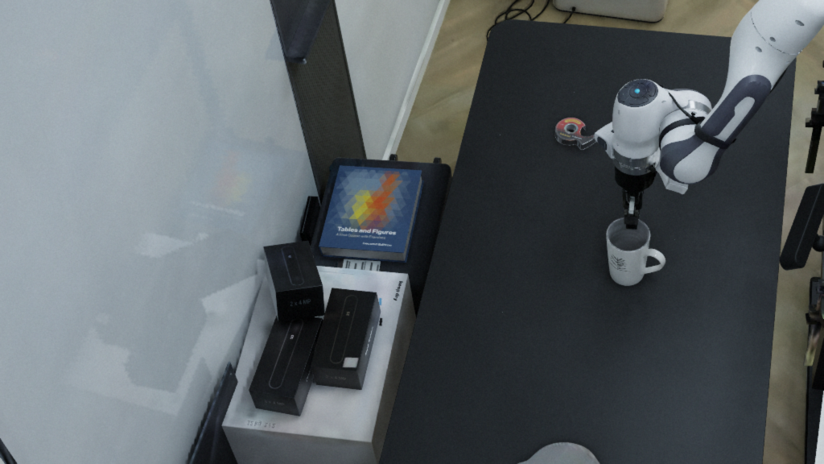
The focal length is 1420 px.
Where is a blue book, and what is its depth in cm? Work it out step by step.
Position in the image: (362, 200)
Edge pixels: (328, 210), (416, 216)
Size in the image = sqrt((416 - 328)^2 + (216 - 210)^2) = 88 px
Actual size ≈ 20.6 cm
Depth = focal length * actual size / size in the image = 1420 * 20.6 / 88 = 332.4 cm
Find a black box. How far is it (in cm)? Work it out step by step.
Position in the image: (339, 341)
Edge pixels: (334, 386), (357, 290)
Size in the image = sqrt((357 - 334)^2 + (386 - 290)^2) = 99 px
Actual size ≈ 21.3 cm
Depth = focal length * actual size / size in the image = 1420 * 21.3 / 99 = 305.5 cm
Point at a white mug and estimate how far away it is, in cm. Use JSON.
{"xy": [632, 253], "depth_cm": 272.8}
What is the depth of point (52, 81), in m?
2.137
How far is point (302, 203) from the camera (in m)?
3.379
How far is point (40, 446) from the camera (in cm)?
227.4
